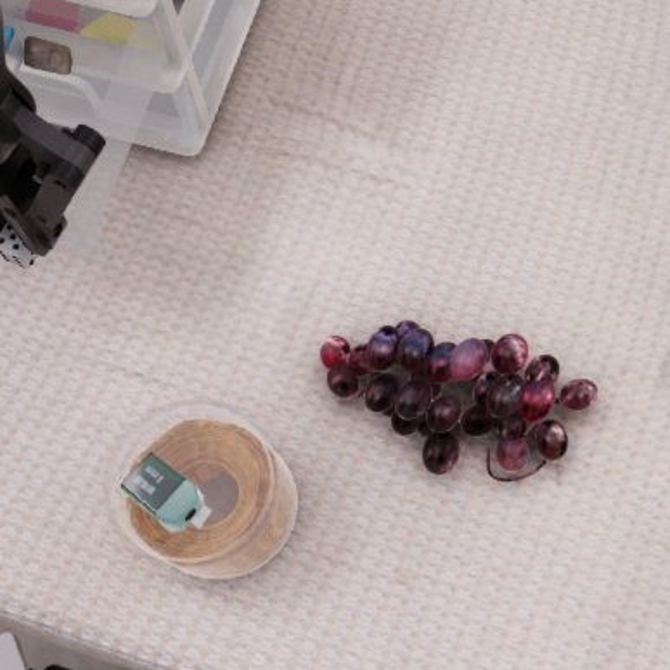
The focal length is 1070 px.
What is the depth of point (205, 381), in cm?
63.3
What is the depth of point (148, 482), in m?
0.52
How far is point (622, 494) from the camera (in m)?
0.61
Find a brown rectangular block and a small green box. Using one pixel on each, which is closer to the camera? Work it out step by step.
Brown rectangular block: pixel (35, 56), depth ≈ 60.7 cm
Small green box: pixel (151, 470), depth ≈ 52.4 cm
Comparison: 52.4 < 60.7
Closer: small green box
